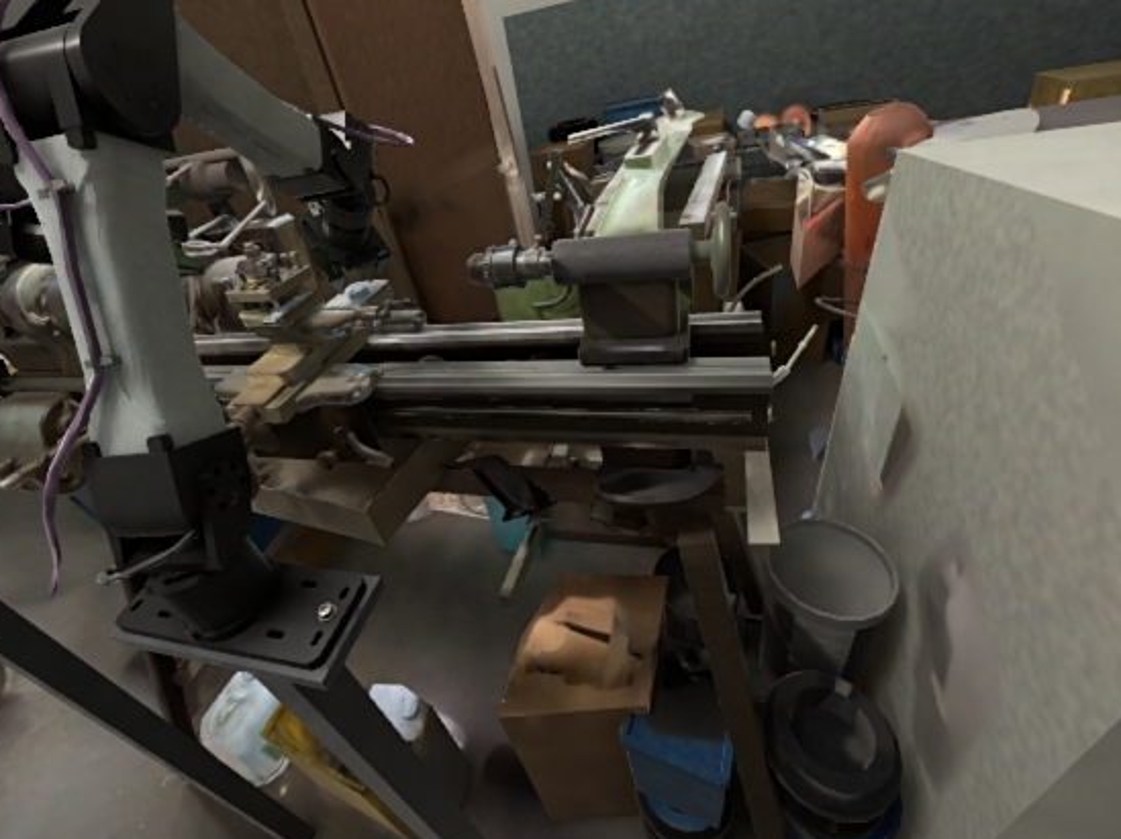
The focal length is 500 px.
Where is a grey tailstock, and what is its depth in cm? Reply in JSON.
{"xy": [603, 276], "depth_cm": 54.2}
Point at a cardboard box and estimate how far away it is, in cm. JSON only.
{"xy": [595, 650], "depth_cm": 90.5}
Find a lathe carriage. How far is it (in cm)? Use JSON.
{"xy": [278, 407], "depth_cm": 60.6}
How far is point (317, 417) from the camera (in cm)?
65.6
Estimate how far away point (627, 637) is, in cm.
91.2
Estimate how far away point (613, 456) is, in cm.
64.0
